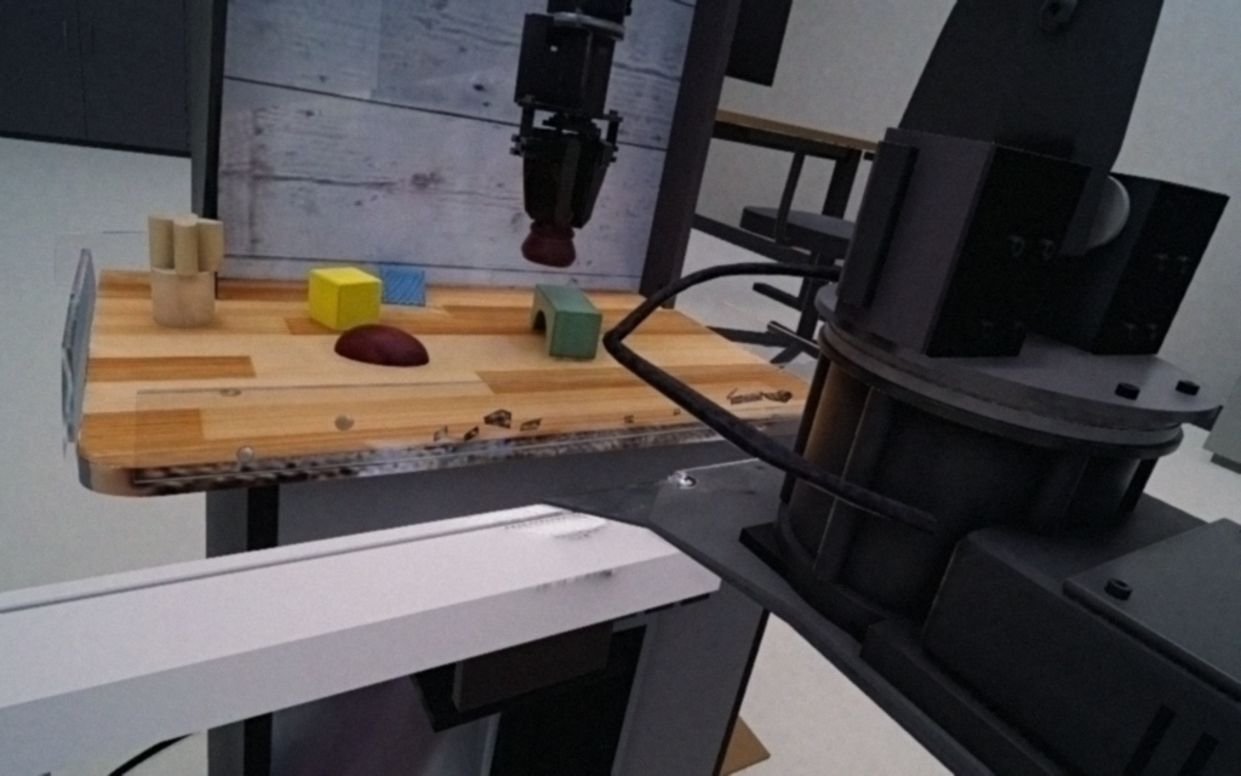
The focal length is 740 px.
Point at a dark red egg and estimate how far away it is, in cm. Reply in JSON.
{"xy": [385, 351], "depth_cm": 38.6}
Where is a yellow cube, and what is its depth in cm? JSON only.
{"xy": [342, 295], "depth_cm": 41.3}
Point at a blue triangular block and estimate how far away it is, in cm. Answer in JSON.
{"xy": [410, 280], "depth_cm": 49.7}
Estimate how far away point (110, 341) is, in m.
0.353
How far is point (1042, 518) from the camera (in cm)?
17.5
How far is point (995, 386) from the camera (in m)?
0.163
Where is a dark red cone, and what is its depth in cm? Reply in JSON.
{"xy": [550, 251], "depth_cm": 43.6}
